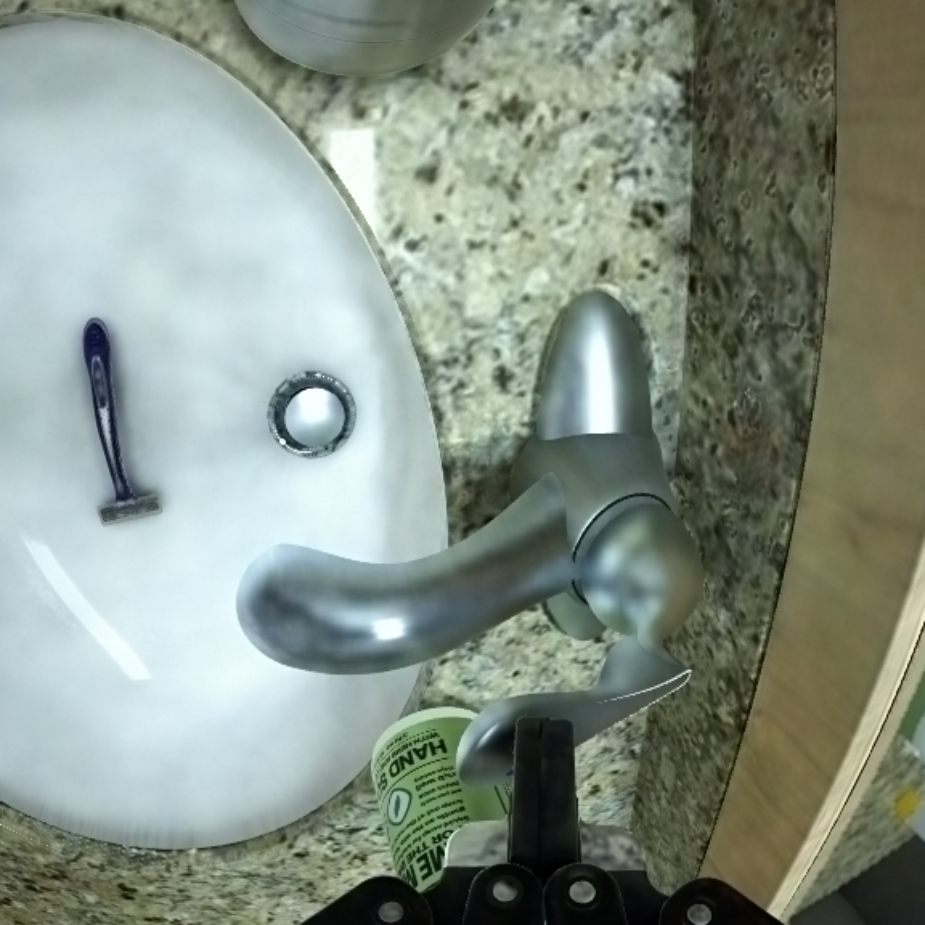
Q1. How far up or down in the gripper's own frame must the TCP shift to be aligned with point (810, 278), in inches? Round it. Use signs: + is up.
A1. 4

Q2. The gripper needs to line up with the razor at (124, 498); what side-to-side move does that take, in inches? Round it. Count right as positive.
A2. -10

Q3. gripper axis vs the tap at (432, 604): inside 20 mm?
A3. No.

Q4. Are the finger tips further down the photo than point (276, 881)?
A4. No.

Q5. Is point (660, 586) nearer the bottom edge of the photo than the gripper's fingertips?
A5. No.

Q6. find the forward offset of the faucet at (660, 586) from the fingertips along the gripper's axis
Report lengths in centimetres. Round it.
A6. 6

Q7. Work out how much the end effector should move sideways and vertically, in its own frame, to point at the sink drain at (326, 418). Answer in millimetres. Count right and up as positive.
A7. (-135, -13)

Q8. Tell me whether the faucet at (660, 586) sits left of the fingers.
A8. No.

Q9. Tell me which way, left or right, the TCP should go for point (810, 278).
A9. right

